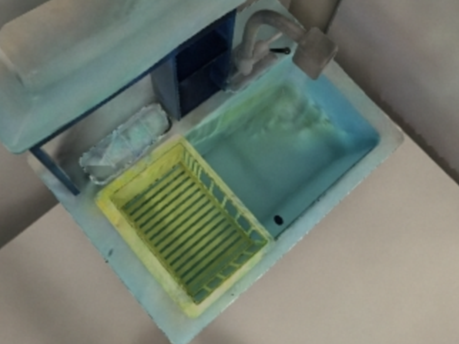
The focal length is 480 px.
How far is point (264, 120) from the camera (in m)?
0.728
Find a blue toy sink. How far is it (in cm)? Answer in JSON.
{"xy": [89, 66], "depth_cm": 37.7}
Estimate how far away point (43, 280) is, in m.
0.614
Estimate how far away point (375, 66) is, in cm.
83.1
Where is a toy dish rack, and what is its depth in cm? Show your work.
Pixel: (110, 203)
Edge pixels: (132, 166), (235, 282)
Span in the image = sqrt((235 - 132)^2 + (282 - 166)^2) = 155 px
Physical span ≈ 18.4 cm
Distance = focal length * physical span / span in the image = 480 * 18.4 / 155 = 57.0 cm
